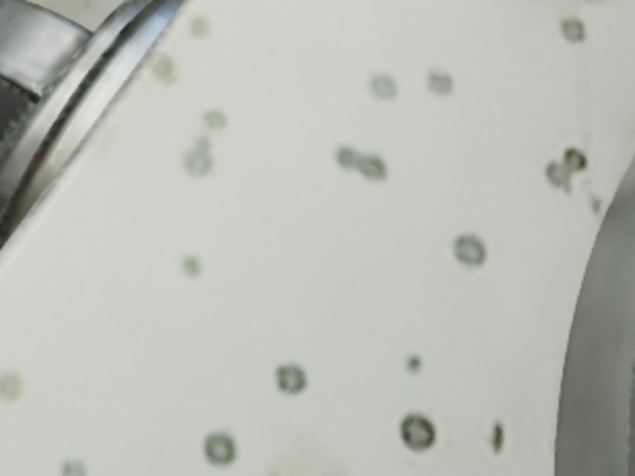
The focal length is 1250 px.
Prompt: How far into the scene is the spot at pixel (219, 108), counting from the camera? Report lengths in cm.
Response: approx. 10.9 cm

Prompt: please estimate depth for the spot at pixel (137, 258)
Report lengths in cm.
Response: approx. 10.2 cm

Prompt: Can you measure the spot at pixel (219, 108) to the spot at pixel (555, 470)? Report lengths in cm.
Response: approx. 4.2 cm

